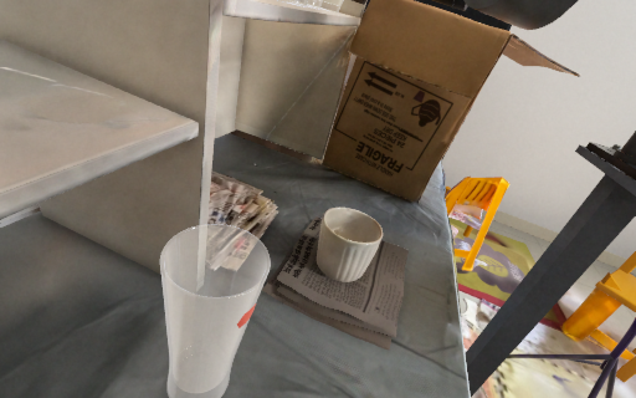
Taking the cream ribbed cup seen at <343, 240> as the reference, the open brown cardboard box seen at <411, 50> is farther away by 6.8 inches.
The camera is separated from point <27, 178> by 5.1 inches.
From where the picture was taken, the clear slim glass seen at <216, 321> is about 6.6 inches away.
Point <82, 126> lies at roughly 6.8 inches from the camera.
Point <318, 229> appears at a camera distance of 18.2 inches.
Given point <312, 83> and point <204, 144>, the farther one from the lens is point <312, 83>.
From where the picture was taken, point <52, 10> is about 8.7 inches away.
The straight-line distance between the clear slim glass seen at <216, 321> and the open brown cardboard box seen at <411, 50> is 20.3 inches.
